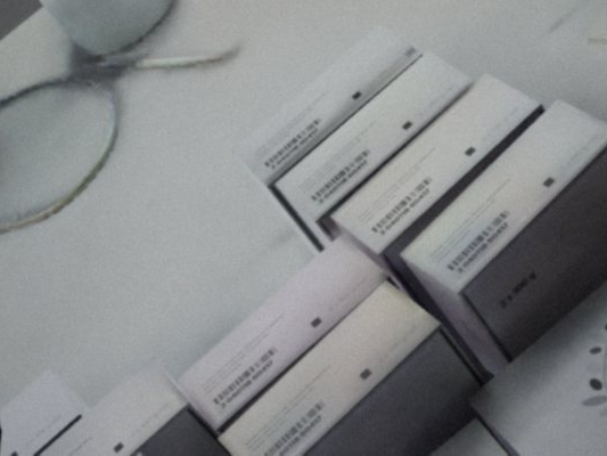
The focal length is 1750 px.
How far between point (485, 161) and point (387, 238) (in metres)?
0.057

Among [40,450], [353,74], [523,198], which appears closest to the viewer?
[523,198]

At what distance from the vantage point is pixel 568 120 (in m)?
0.781

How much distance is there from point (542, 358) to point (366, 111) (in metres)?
0.177

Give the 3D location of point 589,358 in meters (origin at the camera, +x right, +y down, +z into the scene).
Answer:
(0.120, 0.055, 0.736)

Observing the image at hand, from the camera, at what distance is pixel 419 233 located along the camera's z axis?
795mm

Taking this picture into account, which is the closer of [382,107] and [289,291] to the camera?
[289,291]

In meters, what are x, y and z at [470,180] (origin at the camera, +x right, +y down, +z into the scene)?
(0.076, -0.021, 0.797)

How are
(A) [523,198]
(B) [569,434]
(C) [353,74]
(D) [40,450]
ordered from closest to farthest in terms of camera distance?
(B) [569,434] < (A) [523,198] < (D) [40,450] < (C) [353,74]

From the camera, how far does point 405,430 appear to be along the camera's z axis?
0.751 m

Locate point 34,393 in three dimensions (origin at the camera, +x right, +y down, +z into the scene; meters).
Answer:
(-0.131, 0.081, 0.856)

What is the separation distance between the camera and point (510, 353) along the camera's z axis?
0.772m

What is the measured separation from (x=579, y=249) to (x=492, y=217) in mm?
41

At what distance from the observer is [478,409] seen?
750 mm

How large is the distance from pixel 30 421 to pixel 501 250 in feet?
0.822

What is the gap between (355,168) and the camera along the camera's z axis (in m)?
0.840

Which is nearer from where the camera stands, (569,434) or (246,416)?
(569,434)

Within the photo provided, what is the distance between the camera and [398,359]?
73.7cm

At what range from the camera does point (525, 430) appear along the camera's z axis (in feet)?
2.390

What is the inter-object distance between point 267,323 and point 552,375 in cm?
13.6

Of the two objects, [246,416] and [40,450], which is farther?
[40,450]

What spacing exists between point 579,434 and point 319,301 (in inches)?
5.50

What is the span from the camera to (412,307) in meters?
0.754
